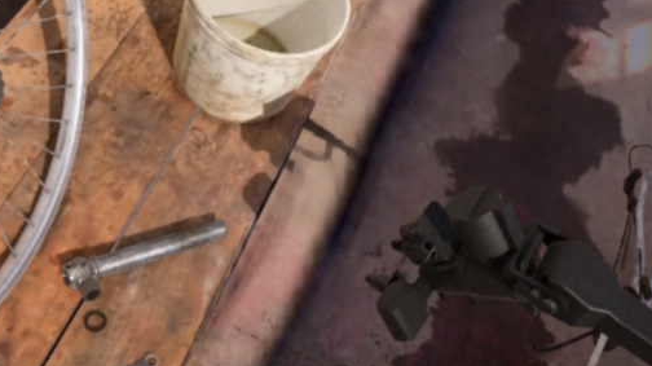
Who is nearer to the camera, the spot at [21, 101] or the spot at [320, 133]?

the spot at [21, 101]

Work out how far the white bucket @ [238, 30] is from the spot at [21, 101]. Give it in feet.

1.0 feet

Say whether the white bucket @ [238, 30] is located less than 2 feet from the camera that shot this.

no

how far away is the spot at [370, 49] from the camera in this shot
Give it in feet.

8.8 feet

